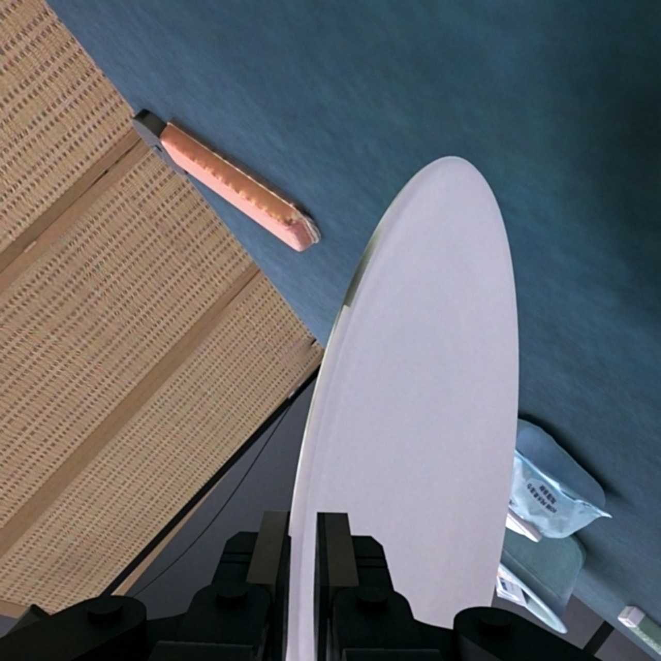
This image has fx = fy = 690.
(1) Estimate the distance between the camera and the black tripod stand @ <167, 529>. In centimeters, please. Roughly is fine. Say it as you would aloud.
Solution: one hundred sixty-six centimetres
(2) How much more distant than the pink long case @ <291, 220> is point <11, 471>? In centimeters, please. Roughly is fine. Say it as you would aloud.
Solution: ninety-three centimetres
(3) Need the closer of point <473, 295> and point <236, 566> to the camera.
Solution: point <236, 566>
